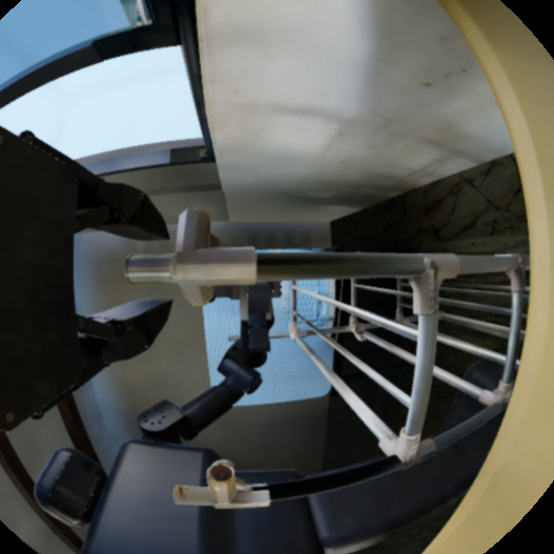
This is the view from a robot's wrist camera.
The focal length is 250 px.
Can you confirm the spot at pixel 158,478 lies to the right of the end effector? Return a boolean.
false
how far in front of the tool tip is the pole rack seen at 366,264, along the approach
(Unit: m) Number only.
0.019
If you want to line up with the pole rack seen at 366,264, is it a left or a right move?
right
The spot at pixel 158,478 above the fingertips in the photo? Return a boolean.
false
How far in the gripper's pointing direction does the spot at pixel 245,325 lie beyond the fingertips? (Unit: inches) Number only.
14.5
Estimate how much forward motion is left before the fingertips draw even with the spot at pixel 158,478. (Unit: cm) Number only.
10.3
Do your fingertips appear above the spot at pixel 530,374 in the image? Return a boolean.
true
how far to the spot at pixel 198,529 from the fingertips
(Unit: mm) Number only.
392
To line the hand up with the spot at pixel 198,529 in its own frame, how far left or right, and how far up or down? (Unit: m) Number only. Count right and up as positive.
(-0.018, -0.390)
